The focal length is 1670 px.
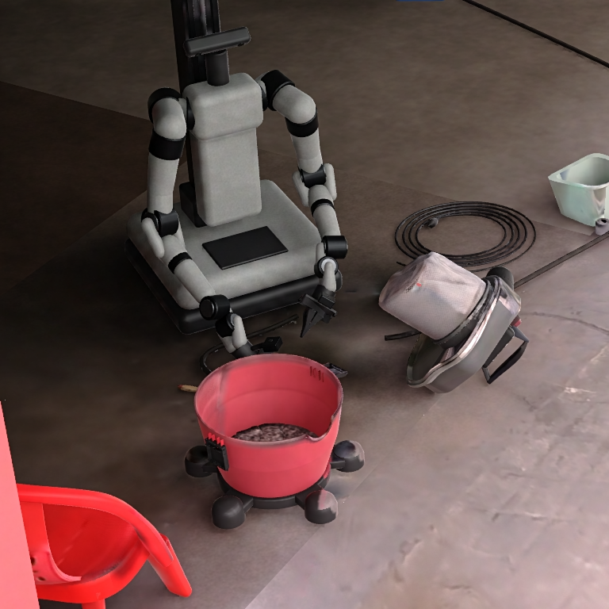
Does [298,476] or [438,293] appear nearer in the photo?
[298,476]

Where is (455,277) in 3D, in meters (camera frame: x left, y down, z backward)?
(-0.375, -0.068, -4.146)

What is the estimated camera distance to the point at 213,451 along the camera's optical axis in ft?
12.668

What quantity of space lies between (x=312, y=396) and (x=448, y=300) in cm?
41.3

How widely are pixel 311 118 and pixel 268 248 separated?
391 millimetres

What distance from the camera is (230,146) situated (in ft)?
14.740

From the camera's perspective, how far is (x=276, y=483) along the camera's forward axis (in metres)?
3.871

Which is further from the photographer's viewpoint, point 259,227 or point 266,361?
point 259,227

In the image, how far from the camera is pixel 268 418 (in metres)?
4.119

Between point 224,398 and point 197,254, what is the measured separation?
666mm

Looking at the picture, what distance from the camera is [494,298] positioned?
413.7 centimetres

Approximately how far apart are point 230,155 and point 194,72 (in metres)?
0.242

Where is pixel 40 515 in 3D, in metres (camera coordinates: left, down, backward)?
(0.511, 0.408, -3.222)

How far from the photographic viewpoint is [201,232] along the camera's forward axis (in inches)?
184.96

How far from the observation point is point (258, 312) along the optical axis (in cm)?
459.4

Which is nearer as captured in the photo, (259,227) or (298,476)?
(298,476)

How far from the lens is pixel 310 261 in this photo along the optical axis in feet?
15.065
